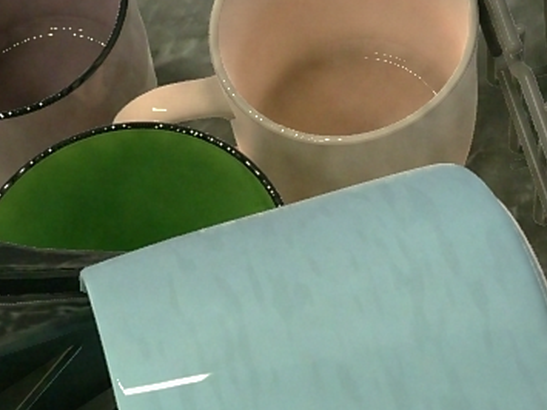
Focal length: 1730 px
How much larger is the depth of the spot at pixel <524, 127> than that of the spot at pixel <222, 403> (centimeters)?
~25.4 centimetres.
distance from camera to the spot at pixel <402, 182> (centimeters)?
~35.9 centimetres.
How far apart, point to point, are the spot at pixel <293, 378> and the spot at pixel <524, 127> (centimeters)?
~27.0 centimetres.
